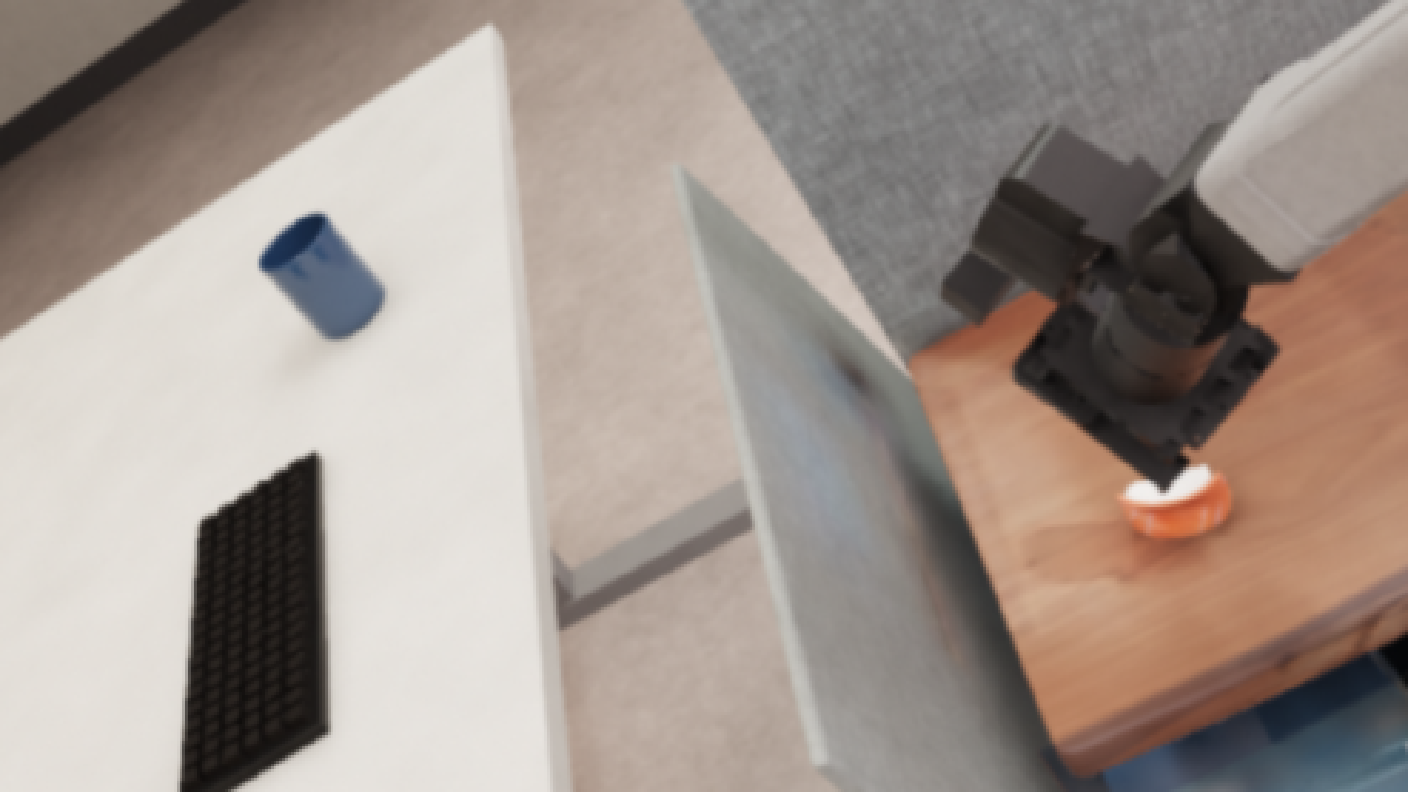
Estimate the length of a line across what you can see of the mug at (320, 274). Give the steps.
True span ≈ 12.3 cm
Endpoints: (284, 231), (364, 326)
Span in pixels = √((364 − 284)² + (326 − 231)²) = 124 px
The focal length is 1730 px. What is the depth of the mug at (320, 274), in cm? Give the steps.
Distance = focal length × true span ÷ span in pixels = 1730 × 12.3 ÷ 124 = 171.6 cm
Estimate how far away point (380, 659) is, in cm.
128.9
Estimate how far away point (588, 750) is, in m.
2.266
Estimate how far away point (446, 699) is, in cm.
121.4
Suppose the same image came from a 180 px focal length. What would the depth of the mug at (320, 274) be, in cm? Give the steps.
Distance = focal length × true span ÷ span in pixels = 180 × 12.3 ÷ 124 = 17.9 cm
